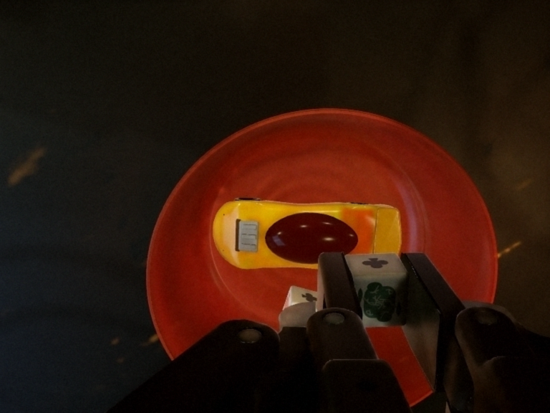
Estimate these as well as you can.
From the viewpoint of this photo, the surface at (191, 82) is 226 millimeters away.
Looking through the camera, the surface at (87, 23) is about 218 millimeters away.
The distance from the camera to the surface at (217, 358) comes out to 110 millimeters.
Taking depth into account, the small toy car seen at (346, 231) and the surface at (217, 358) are 123 millimeters apart.
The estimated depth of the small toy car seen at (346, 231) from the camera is 226 millimeters.
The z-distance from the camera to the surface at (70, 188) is 238 millimeters.
